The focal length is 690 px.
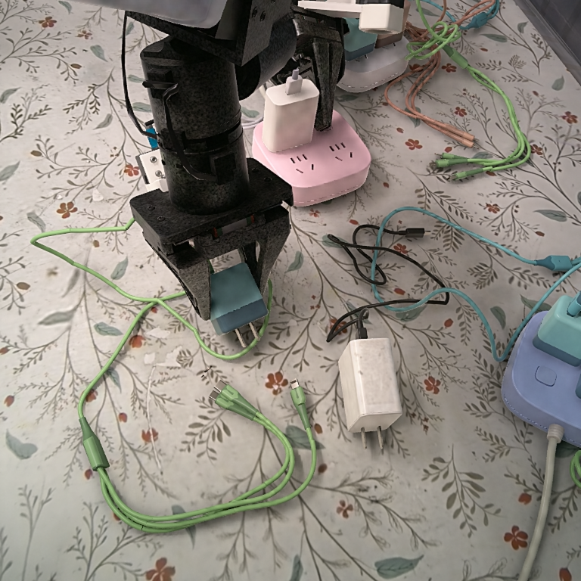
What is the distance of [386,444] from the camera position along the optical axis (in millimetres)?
527

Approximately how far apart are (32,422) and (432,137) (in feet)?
1.581

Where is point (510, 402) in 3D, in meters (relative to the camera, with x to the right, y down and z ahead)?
(0.173, 0.088, 0.543)

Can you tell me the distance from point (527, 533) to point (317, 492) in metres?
0.155

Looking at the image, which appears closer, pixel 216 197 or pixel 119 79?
pixel 216 197

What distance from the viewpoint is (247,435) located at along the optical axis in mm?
519

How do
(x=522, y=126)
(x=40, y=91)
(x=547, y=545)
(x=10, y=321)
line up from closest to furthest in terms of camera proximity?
(x=547, y=545) < (x=10, y=321) < (x=40, y=91) < (x=522, y=126)

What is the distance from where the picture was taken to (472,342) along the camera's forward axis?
588 mm

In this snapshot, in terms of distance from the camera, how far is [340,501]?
49.7cm

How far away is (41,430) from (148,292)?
0.142 meters

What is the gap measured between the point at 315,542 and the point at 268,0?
1.155ft

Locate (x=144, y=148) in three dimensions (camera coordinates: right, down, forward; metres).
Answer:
(-0.144, -0.139, 0.679)

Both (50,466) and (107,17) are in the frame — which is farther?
(107,17)

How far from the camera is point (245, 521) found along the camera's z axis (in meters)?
0.482

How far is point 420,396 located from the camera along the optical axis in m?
0.553

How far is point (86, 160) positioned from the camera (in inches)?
26.05

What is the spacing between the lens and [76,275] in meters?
0.585
